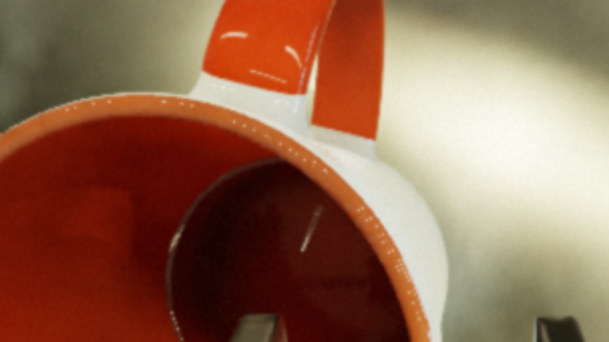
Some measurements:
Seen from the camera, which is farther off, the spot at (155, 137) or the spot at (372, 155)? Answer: The spot at (372, 155).
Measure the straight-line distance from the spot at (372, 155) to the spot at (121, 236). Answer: 6.3cm.
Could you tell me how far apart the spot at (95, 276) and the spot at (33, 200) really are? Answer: 3.6cm.
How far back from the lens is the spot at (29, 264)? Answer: 15.3cm.
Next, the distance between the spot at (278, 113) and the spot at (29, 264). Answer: 6.1cm.
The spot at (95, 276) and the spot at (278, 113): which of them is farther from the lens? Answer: The spot at (95, 276).
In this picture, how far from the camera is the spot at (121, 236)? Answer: 17.8cm.
